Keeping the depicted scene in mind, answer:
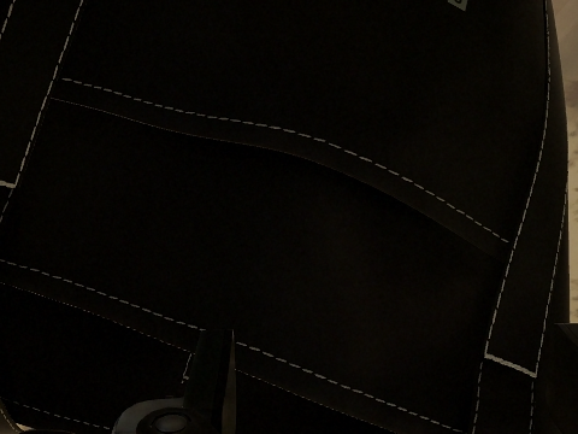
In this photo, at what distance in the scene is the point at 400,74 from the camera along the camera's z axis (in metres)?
0.30

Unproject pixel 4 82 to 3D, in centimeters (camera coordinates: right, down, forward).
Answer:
(-11.2, -5.3, 28.5)

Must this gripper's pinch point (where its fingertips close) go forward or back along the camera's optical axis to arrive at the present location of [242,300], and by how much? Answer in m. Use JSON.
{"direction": "forward", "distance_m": 0.128}

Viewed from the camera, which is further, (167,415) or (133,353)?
(133,353)

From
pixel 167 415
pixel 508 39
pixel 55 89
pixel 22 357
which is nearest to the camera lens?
pixel 167 415

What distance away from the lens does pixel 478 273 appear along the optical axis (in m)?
0.32

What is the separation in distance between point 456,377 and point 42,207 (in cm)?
18.5

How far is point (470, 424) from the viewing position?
0.967 ft

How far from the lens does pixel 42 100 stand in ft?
0.96

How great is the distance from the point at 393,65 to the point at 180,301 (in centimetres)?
13.1

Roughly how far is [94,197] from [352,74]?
0.387ft

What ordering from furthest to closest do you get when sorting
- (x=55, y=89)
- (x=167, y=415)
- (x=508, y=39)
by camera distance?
(x=508, y=39) → (x=55, y=89) → (x=167, y=415)

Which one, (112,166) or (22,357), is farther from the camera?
(22,357)

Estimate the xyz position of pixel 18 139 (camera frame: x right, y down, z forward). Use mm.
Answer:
(-108, -31, 292)

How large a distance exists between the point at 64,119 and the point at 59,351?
0.434ft

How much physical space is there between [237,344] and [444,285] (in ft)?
0.29

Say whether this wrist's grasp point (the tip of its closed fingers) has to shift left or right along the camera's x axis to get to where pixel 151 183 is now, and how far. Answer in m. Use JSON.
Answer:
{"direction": "left", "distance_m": 0.079}

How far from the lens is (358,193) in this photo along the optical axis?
29.9 centimetres

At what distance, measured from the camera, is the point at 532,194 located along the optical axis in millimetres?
335

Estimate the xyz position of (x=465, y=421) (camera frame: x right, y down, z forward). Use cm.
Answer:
(7.1, 8.2, 30.0)

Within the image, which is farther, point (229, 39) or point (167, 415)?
point (229, 39)

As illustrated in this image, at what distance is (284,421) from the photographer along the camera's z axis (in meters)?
0.39

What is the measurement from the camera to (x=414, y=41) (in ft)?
1.02

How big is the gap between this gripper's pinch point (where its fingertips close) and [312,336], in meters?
0.13

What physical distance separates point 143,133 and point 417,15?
126mm

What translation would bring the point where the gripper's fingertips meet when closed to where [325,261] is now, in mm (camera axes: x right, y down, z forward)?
(-7, -14, 127)

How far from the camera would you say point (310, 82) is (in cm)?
29.5
